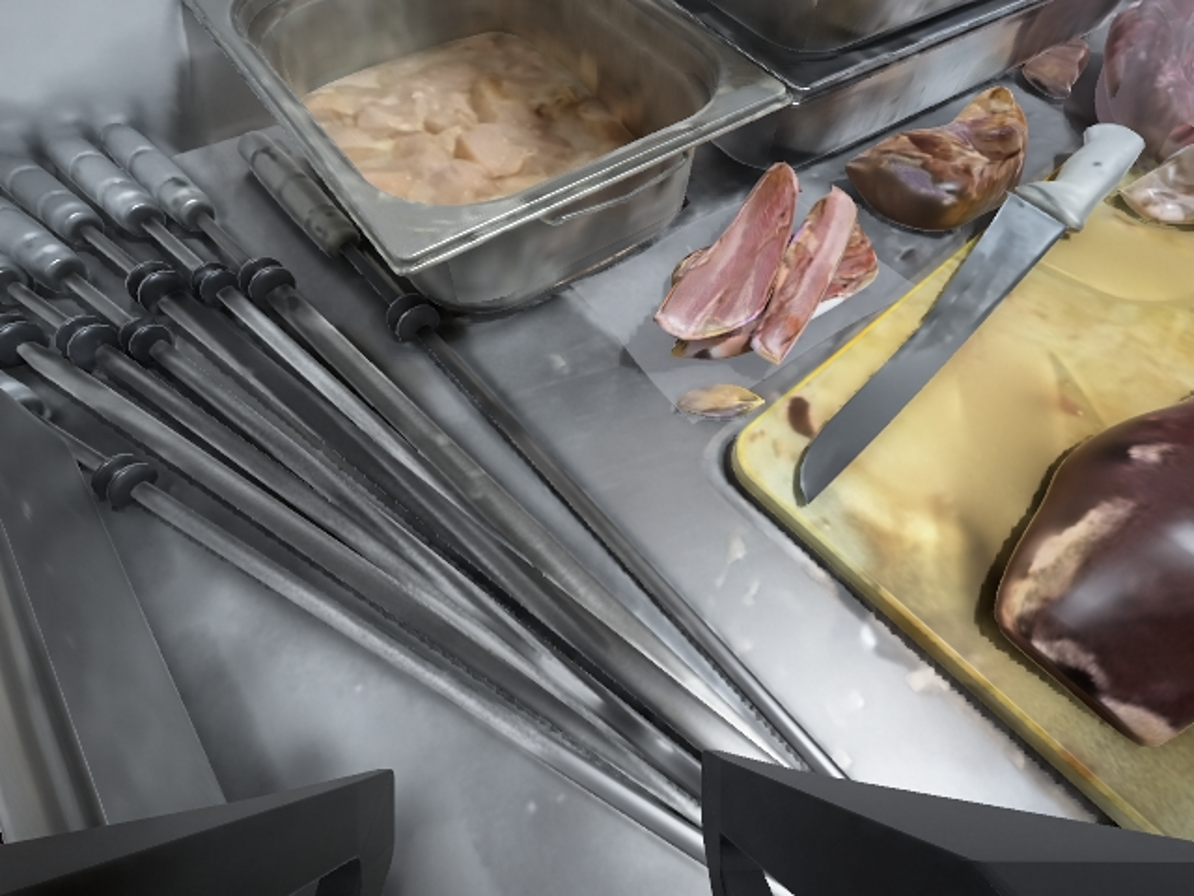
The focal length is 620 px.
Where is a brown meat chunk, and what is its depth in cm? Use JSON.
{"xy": [969, 159], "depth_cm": 43.3}
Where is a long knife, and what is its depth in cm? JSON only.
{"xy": [971, 303], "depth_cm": 38.7}
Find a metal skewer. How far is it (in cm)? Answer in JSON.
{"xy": [111, 183], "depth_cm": 42.1}
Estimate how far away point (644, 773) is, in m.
0.266
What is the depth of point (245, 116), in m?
0.495
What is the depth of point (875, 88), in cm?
45.4
